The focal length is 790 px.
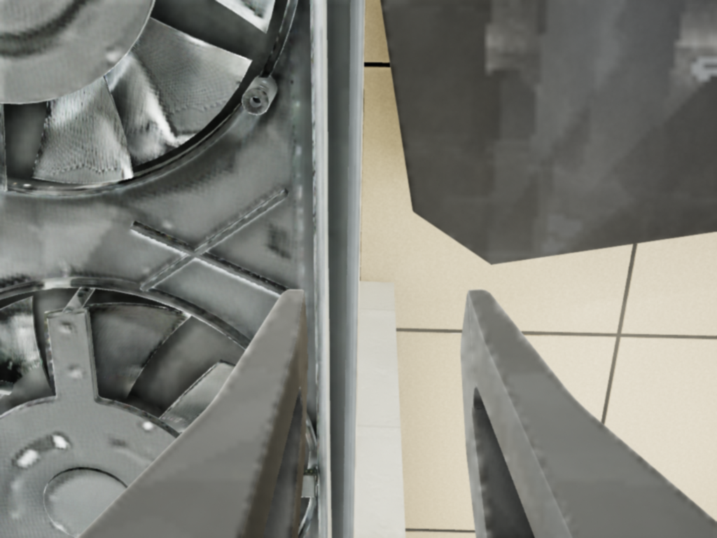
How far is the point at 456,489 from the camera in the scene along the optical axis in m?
1.121

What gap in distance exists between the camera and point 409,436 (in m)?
1.084

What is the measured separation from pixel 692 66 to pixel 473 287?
418 millimetres

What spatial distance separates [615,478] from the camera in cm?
7.7

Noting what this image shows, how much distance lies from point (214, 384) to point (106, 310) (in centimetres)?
2.6

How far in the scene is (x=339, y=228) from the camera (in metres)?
0.154

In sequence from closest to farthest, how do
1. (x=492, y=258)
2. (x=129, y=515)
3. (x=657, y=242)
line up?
(x=129, y=515), (x=492, y=258), (x=657, y=242)

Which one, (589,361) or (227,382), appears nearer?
(227,382)

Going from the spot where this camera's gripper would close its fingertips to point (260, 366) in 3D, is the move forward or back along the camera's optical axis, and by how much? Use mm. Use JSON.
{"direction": "back", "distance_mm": 28}

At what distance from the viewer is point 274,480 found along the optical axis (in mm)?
90

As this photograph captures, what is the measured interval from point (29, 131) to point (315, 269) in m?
0.059

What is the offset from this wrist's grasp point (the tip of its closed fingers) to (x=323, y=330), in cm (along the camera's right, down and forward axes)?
(-1.1, 0.4, 2.6)

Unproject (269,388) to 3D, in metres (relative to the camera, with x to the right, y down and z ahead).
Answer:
(-0.010, 0.014, 0.093)

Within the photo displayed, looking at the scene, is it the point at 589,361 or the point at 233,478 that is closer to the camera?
the point at 233,478

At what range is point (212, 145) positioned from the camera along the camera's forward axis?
14.6 centimetres

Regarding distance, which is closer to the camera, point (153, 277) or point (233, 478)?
point (233, 478)

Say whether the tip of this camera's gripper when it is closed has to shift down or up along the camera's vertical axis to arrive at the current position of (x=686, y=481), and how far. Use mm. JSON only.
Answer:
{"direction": "down", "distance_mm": 289}

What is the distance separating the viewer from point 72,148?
0.145 m

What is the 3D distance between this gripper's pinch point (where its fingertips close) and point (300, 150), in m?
0.039

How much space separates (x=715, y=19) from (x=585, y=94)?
11.0 centimetres

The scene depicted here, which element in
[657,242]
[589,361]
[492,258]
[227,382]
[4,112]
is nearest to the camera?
[227,382]

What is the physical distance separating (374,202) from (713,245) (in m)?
0.410

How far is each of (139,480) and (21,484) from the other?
10.4cm

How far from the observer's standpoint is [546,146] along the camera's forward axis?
660 millimetres

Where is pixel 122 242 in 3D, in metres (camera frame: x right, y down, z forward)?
(-0.046, -0.005, 0.155)

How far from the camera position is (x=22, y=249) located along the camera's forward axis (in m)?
0.156

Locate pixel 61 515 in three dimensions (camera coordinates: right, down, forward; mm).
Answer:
(-63, 52, 167)
